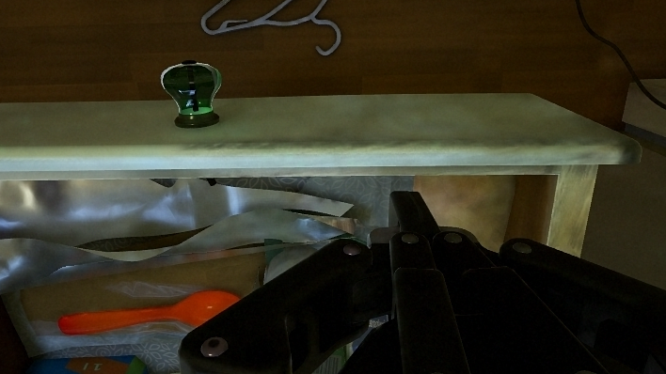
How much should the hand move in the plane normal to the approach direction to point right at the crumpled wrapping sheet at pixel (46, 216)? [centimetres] left: 23.8 cm, down: 6.2 cm
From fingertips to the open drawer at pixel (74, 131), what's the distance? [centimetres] 18.7 cm
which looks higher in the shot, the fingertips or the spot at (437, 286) the fingertips
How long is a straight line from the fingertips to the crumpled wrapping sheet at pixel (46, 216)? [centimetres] 27.9 cm
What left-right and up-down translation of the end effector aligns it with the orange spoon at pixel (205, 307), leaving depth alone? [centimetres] left: 12.6 cm, down: 14.0 cm
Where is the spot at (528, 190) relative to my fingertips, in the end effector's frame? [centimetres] right: 9.1 cm, down: 2.2 cm, forward: 7.7 cm
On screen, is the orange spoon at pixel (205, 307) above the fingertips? no
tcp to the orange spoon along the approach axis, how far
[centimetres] 12.5 cm
